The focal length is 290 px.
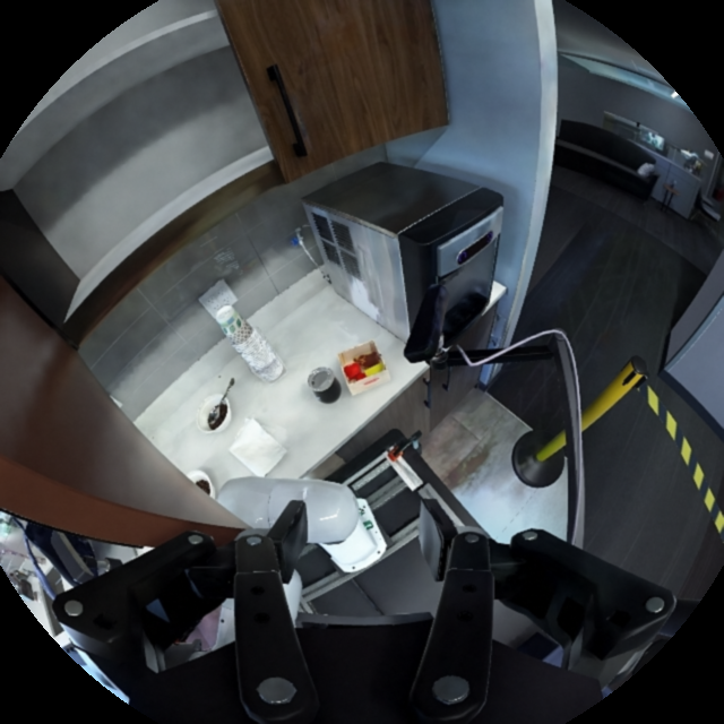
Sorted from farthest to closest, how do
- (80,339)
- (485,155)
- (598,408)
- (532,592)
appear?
1. (598,408)
2. (485,155)
3. (80,339)
4. (532,592)

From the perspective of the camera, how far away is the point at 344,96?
0.452m

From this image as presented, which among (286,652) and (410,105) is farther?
(410,105)

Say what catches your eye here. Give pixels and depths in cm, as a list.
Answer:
- white napkins (253, 438): 87.0 cm
- light wooden box (373, 381): 88.4 cm

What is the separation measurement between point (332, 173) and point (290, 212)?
0.222 metres

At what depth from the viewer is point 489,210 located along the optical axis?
61.9cm

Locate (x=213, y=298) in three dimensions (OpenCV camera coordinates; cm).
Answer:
(-52.8, -22.7, 90.4)

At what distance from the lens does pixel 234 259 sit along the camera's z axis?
0.884 m

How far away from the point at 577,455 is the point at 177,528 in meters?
0.499

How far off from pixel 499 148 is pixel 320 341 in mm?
916

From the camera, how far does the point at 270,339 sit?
112.5cm

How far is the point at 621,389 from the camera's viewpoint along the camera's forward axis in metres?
0.635

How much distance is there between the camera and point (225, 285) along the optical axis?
2.992 feet

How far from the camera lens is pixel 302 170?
0.529m

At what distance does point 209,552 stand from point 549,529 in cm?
176.0

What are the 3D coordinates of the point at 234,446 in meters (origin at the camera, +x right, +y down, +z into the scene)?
(-0.425, 0.282, 0.862)

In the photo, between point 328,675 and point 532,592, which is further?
point 532,592

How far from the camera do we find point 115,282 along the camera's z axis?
411mm
